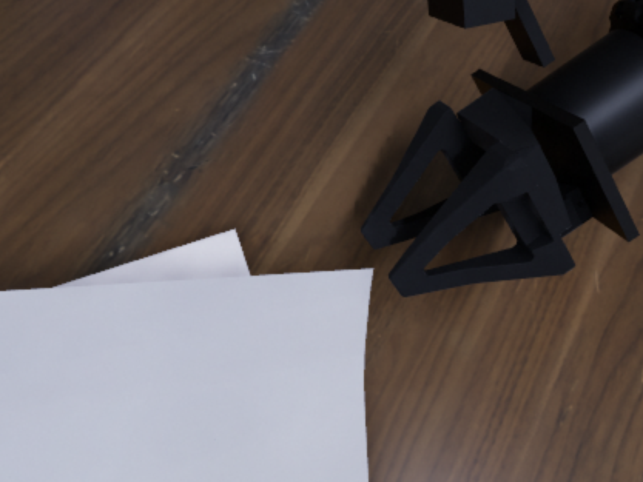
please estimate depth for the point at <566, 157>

302 mm

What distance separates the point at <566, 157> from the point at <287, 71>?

225 mm

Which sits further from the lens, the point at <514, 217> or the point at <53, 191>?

the point at <53, 191>

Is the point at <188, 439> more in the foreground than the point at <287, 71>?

yes

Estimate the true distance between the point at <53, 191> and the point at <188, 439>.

176 mm

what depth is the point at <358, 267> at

409 mm

